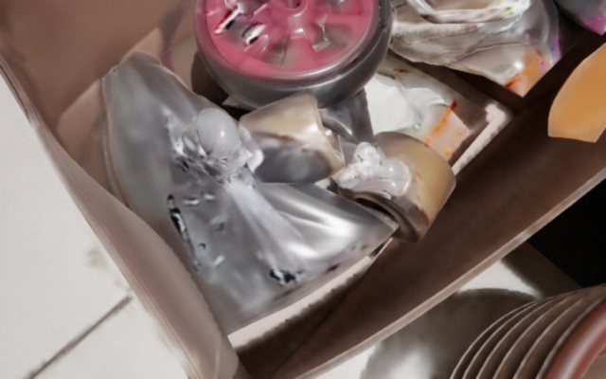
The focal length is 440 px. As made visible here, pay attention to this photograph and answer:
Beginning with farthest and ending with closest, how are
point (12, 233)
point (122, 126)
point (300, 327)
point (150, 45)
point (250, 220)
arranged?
1. point (12, 233)
2. point (300, 327)
3. point (150, 45)
4. point (122, 126)
5. point (250, 220)

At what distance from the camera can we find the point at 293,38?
1.085ft

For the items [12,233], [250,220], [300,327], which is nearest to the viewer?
[250,220]

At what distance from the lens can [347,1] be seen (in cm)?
34.9

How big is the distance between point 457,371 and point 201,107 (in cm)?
29.6

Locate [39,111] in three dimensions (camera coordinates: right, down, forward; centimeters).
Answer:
(-20.6, -6.1, 34.7)

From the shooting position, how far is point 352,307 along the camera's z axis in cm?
45.1

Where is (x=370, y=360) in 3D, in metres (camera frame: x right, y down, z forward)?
(0.073, 0.184, 0.477)

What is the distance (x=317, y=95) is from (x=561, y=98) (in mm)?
160

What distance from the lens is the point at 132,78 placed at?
1.151ft

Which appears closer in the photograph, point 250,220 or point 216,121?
point 216,121

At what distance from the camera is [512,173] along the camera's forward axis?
0.441 metres

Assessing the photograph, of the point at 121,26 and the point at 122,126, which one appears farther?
the point at 121,26

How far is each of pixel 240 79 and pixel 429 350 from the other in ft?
1.150

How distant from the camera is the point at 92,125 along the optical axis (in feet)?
1.376

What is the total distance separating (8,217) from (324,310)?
404 millimetres

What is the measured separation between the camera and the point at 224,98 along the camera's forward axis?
395 mm

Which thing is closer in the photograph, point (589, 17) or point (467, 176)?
point (589, 17)

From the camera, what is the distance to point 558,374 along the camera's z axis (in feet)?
0.737

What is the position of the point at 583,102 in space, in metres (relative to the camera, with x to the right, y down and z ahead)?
(0.176, -0.054, 0.279)

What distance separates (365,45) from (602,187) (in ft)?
0.772

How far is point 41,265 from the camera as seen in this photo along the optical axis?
526 mm

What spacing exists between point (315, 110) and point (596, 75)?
18.3cm
